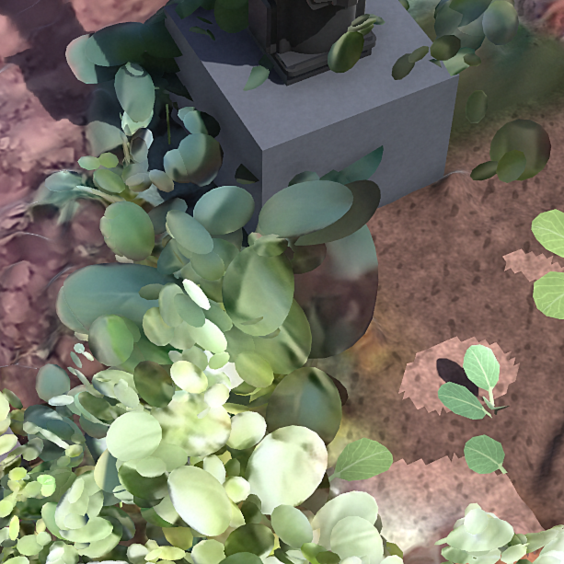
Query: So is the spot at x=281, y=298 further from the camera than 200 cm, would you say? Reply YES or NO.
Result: NO
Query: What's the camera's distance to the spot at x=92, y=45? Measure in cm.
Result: 99.7 cm
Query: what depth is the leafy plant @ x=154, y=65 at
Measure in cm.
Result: 99.6 cm
